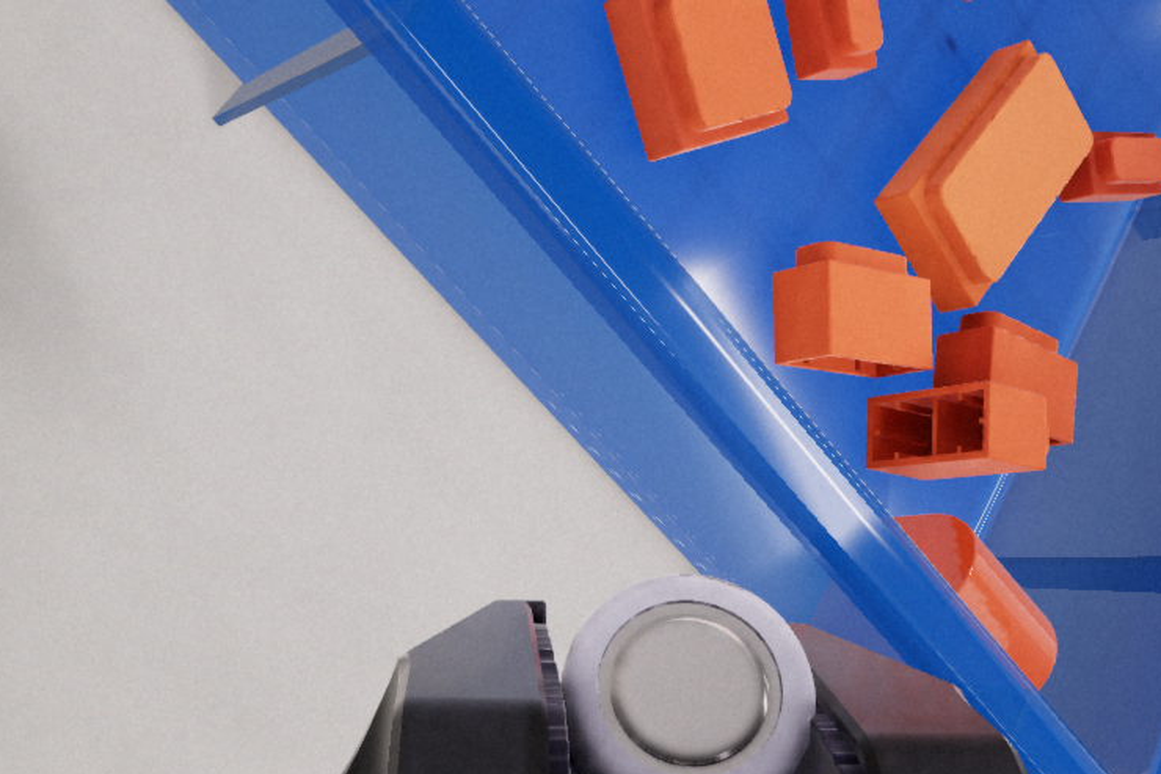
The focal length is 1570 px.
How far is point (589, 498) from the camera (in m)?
0.293
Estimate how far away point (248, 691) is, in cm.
24.8
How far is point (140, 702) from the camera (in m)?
0.237
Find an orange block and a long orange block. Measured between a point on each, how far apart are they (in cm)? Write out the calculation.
Orange block: pixel (868, 289), depth ≈ 31.6 cm
Long orange block: pixel (951, 236), depth ≈ 33.9 cm
Offset across the image ≈ 2.7 cm
Depth offset = 33.9 - 31.6 = 2.3 cm
Straight-line distance = √(offset across the image² + depth offset²) = √(2.7² + 2.3²) = 3.5 cm
